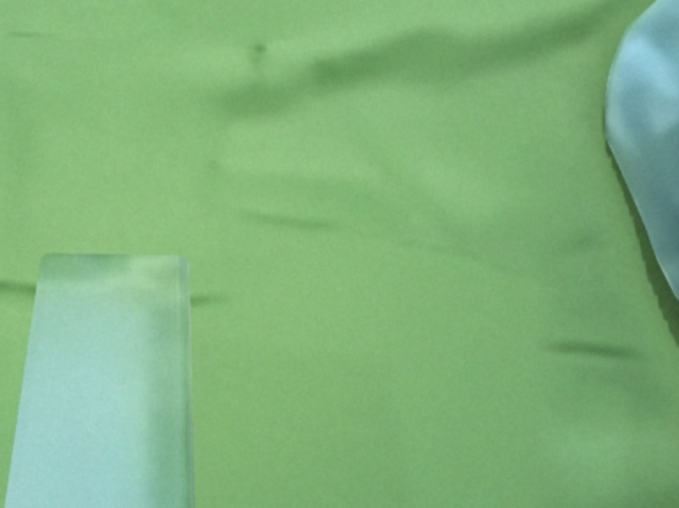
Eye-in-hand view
The camera is separated from the spot at pixel (265, 234) by 0.18m.
Straight-line distance, the spot at pixel (478, 166) to the spot at pixel (597, 391): 0.07m.
distance from the spot at pixel (265, 234) to the spot at pixel (343, 399) is roughly 0.05m
Of the two, the spot at pixel (597, 391) and the spot at pixel (613, 257), the one nearest the camera is the spot at pixel (597, 391).
Seen from the camera, the spot at pixel (223, 289) lies at a depth of 0.17m.
The Euclidean distance from the spot at pixel (223, 289) to the spot at pixel (613, 257) measures 0.10m.
Comparing the spot at pixel (343, 399) with the spot at pixel (478, 166), the object at greater depth is the spot at pixel (478, 166).
